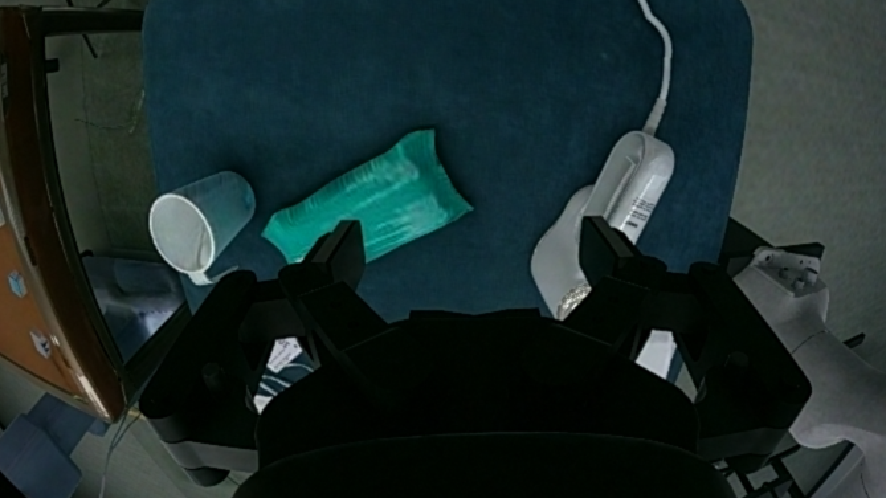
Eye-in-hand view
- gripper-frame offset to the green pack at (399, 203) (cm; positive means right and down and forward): [-6.2, 5.5, 18.4]
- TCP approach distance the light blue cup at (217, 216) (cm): 13.6
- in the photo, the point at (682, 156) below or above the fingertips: above
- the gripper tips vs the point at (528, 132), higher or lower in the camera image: lower
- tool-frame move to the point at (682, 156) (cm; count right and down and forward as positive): [22.8, 2.1, 22.9]
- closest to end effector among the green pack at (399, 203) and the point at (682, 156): green pack
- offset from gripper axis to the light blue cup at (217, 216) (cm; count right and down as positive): [-22.1, 4.8]
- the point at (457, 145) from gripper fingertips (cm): 22.5
